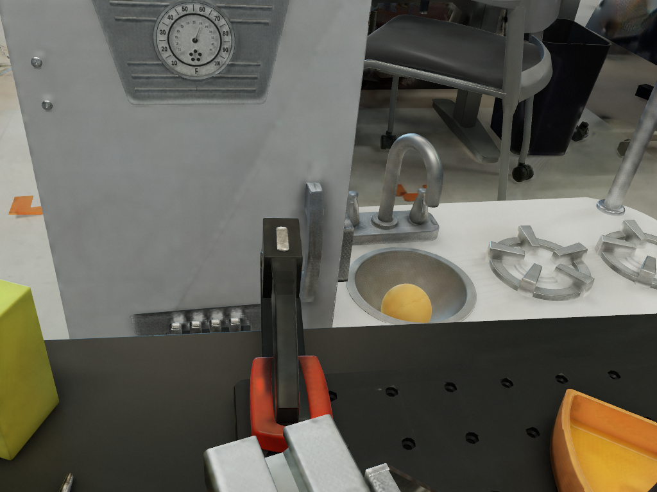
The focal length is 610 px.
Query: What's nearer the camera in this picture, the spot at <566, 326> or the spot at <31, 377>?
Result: spot at <31, 377>
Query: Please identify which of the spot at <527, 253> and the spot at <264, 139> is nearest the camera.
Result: spot at <264, 139>
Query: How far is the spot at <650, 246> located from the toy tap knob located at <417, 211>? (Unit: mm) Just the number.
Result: 351
